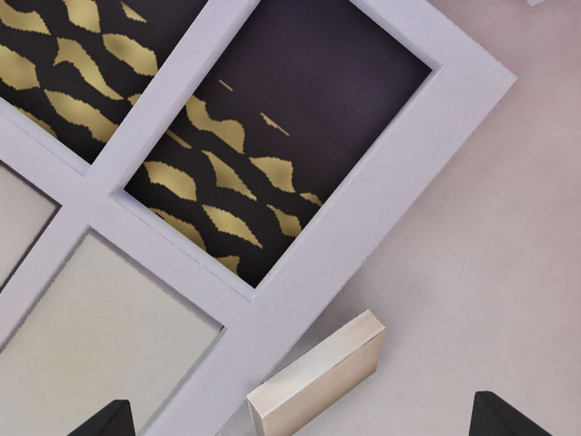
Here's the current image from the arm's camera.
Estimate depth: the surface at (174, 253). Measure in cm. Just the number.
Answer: 17.8
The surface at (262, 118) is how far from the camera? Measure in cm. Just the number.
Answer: 18.2
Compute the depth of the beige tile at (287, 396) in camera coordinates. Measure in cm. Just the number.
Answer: 18.3
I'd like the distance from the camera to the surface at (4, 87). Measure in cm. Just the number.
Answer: 18.3
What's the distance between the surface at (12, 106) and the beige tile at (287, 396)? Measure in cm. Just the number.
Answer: 12.9
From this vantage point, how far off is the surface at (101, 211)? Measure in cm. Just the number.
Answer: 17.6
